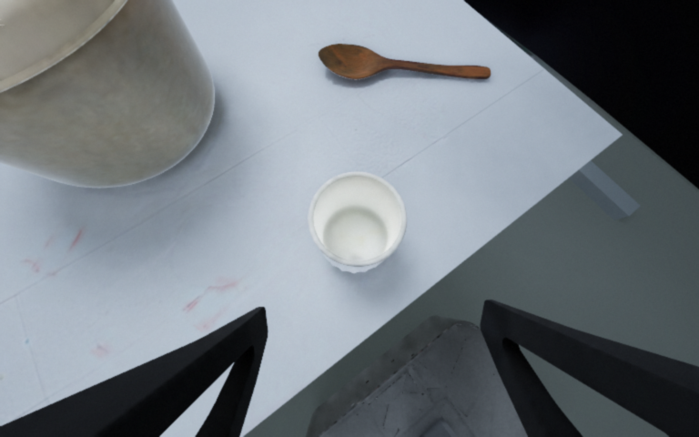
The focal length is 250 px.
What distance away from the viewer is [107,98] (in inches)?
6.03

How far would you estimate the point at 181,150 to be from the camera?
22.1 cm

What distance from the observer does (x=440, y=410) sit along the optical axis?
1.805 ft

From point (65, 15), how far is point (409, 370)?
26.77 inches

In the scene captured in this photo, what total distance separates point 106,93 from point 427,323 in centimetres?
78.5

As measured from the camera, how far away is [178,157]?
0.736 ft

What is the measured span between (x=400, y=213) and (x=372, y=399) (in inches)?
21.88

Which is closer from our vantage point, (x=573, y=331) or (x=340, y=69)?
(x=573, y=331)

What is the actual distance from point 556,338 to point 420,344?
628 millimetres

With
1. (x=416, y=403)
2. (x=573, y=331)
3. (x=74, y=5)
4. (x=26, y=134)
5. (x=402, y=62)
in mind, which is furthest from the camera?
(x=416, y=403)

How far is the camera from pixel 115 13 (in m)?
0.128

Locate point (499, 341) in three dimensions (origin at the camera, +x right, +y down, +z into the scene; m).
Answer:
(0.054, 0.045, 0.092)

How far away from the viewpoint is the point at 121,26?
14.2 centimetres

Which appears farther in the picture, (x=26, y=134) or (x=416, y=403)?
(x=416, y=403)

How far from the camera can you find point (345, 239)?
22.1 cm

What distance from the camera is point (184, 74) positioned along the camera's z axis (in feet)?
0.637

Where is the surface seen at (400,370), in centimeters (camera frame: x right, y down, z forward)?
(11.5, 34.0, 56.9)

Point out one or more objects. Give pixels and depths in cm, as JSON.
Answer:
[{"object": "brown wooden spoon", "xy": [342, 65], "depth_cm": 27.9}, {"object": "small white ribbed cup", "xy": [377, 220], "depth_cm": 22.5}]
